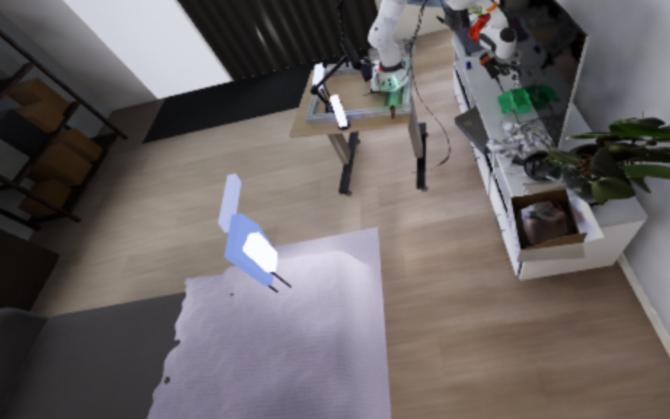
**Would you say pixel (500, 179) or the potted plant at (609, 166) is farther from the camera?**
pixel (500, 179)

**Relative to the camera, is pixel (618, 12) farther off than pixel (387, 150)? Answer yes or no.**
no

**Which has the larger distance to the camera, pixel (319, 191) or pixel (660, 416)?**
pixel (319, 191)

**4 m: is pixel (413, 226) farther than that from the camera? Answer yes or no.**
no

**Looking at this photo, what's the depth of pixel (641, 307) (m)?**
1.49 m

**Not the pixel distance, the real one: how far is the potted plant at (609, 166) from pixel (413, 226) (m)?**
1.30 m

